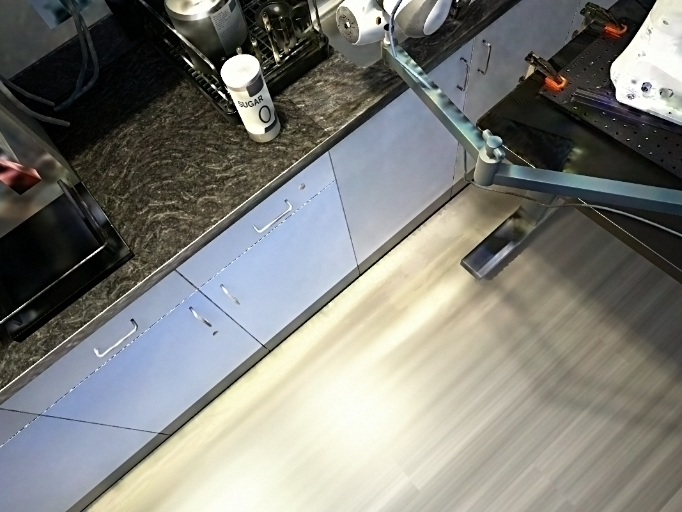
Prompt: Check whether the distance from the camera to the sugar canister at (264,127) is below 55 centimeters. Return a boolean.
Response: False

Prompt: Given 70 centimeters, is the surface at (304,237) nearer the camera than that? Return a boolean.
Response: False

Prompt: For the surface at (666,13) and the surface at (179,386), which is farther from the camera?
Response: The surface at (179,386)

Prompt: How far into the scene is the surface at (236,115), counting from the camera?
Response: 106.8 centimeters

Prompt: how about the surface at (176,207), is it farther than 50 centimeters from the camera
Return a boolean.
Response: True

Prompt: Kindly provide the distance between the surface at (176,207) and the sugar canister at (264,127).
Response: 25.8 centimeters

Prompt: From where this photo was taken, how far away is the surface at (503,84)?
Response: 148.5 centimeters

